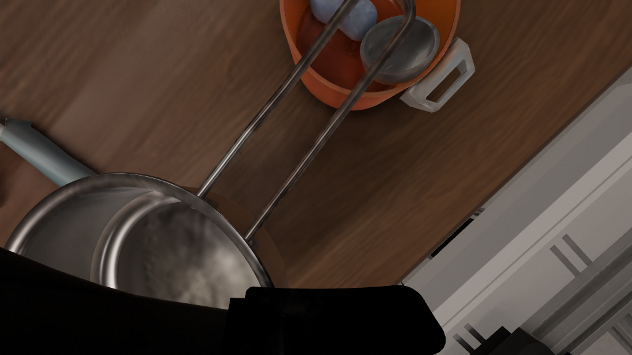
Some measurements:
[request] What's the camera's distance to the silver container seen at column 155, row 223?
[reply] Around 79mm
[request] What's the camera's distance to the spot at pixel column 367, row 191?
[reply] Around 136mm
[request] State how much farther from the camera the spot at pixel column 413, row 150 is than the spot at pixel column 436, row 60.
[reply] Around 44mm
